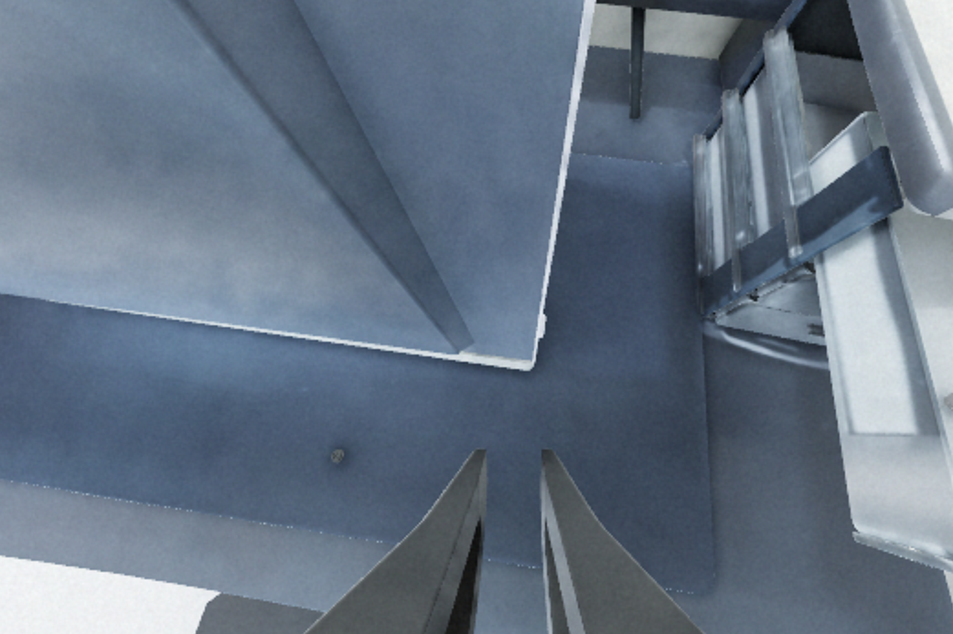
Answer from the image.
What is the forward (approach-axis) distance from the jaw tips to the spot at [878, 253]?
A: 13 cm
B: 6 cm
B
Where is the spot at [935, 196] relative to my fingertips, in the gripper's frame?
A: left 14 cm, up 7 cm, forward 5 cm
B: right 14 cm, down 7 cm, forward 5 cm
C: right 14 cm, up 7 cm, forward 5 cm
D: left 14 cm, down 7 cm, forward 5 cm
C
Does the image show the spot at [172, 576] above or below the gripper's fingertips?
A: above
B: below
B
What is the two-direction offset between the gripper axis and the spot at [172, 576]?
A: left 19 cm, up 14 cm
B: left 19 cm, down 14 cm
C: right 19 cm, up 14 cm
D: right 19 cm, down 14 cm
B
